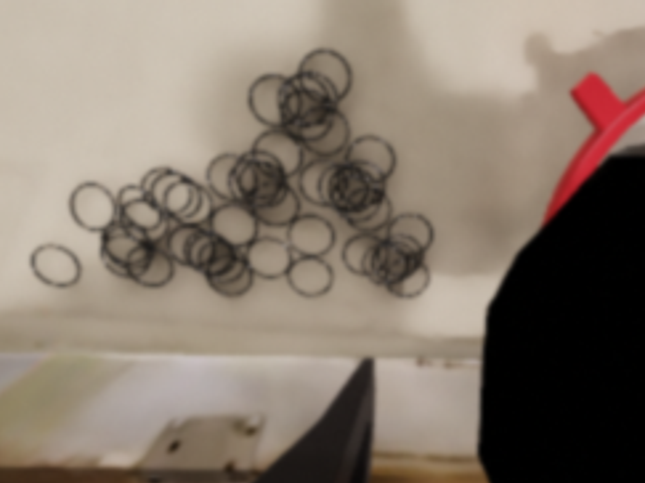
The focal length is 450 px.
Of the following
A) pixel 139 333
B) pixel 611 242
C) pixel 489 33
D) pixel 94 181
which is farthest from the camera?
pixel 139 333

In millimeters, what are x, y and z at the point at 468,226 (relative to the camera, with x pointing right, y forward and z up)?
(63, 174, 7)

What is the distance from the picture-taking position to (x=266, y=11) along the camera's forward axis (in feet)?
0.498

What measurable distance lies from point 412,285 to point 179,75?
0.398 ft

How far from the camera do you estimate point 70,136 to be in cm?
18.6

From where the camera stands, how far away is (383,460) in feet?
0.531

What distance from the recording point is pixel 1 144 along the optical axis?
0.630 ft

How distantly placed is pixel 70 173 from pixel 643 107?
0.660 ft

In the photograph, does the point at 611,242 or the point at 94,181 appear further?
the point at 94,181

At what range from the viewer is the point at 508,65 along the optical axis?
0.470 feet

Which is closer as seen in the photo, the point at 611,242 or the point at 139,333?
the point at 611,242

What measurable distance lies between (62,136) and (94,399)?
101 mm

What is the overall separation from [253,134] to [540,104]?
0.108 m

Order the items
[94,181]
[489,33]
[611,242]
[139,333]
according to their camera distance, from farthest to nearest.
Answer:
[139,333], [94,181], [489,33], [611,242]

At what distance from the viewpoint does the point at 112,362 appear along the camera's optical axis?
0.226 metres

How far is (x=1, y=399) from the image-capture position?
0.688 ft

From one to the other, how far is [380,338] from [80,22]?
0.166m

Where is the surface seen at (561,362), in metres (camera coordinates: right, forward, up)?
(0.011, 0.019, -0.005)

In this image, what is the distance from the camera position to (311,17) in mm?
150

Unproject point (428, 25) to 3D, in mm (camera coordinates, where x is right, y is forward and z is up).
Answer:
(39, 143, 76)

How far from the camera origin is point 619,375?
0.018 m

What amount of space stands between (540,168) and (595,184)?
6.43 inches
